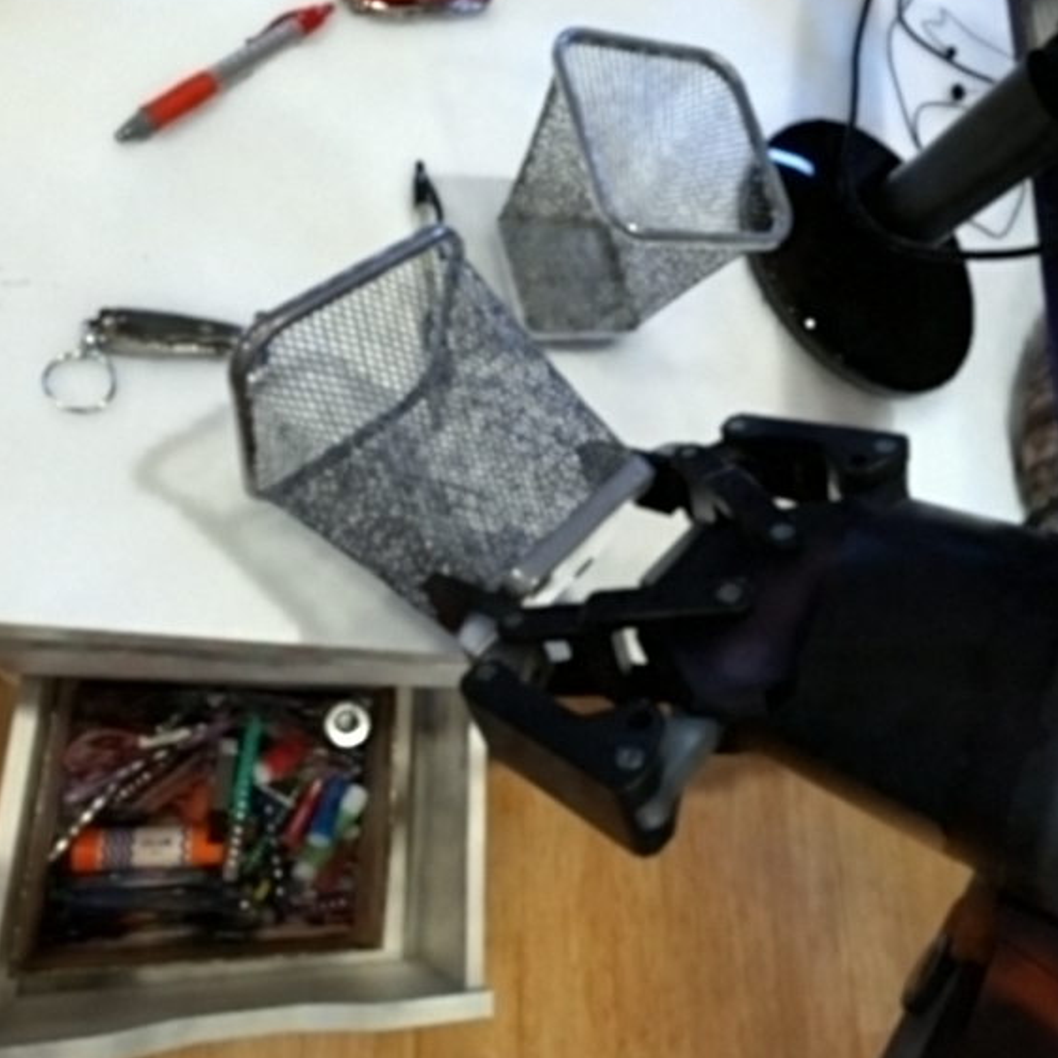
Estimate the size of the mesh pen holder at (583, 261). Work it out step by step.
True size ≈ 13.5 cm
Edge pixels: (569, 27), (668, 305)
Size in the image = sqrt((668 - 569)^2 + (305 - 27)^2) = 295 px
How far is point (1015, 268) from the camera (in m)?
0.606
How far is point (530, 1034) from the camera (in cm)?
100.8
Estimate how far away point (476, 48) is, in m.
0.447
